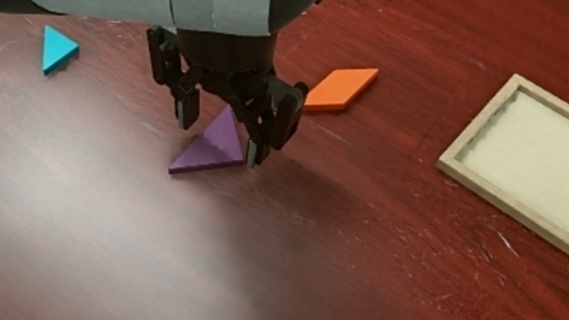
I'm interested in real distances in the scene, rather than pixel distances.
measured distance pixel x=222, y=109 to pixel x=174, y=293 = 0.196 metres
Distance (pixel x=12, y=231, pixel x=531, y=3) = 0.631 metres
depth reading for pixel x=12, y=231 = 0.510 metres
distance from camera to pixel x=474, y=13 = 0.747 metres
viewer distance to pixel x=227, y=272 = 0.508 metres
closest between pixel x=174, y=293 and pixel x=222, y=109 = pixel x=174, y=293
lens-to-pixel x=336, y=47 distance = 0.685 metres
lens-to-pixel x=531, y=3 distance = 0.771 metres
